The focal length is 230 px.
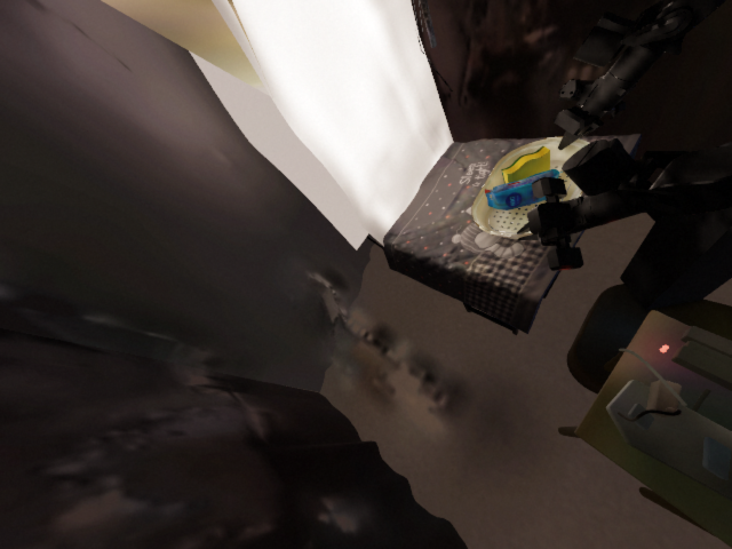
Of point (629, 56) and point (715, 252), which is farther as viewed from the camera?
point (715, 252)

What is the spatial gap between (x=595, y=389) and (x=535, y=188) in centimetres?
89.7

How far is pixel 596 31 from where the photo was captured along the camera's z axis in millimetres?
439

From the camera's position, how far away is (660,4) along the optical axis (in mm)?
404

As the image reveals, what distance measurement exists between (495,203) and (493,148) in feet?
0.99

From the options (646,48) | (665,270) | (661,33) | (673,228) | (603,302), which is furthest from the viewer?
(603,302)

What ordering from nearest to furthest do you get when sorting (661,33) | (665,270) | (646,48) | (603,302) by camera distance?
(661,33) → (646,48) → (665,270) → (603,302)

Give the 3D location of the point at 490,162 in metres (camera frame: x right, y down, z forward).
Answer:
(0.409, -0.367, 0.767)

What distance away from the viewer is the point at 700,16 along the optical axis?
14.08 inches

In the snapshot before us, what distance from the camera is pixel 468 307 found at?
4.096 feet

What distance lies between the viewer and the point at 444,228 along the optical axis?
730mm

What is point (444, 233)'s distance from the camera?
718 mm

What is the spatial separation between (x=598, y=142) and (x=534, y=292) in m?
0.29

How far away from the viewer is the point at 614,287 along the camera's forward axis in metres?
0.91

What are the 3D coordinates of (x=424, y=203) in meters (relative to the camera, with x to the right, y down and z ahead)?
(0.210, -0.255, 0.830)

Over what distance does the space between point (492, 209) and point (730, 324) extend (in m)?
0.85

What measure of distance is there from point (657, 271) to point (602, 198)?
63.7 centimetres

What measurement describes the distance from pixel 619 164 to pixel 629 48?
0.32 metres

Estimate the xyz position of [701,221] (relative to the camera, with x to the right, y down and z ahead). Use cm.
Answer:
(78.4, -12.4, 54.4)

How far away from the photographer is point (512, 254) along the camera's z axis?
0.58 m

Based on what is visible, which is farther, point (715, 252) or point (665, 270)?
point (665, 270)

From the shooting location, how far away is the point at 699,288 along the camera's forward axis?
0.71 metres

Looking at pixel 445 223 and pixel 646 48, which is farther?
pixel 445 223
